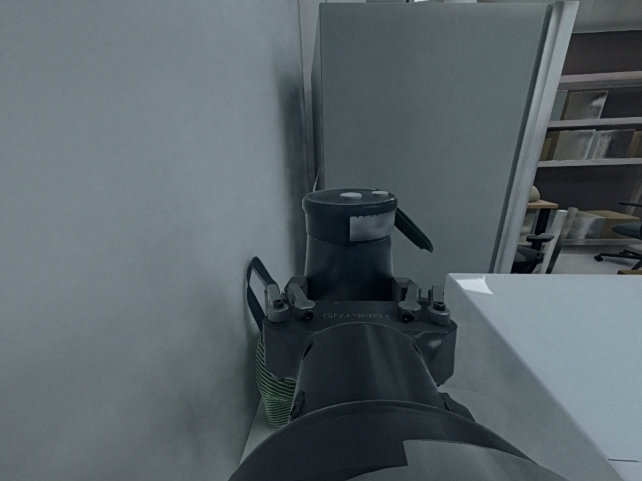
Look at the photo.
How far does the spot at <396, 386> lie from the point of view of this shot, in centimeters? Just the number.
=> 6.0
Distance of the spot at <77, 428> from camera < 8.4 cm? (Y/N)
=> N
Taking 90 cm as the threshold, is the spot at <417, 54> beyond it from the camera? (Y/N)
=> N
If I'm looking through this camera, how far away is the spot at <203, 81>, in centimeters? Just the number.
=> 30.6
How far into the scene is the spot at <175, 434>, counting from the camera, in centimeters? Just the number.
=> 25.3
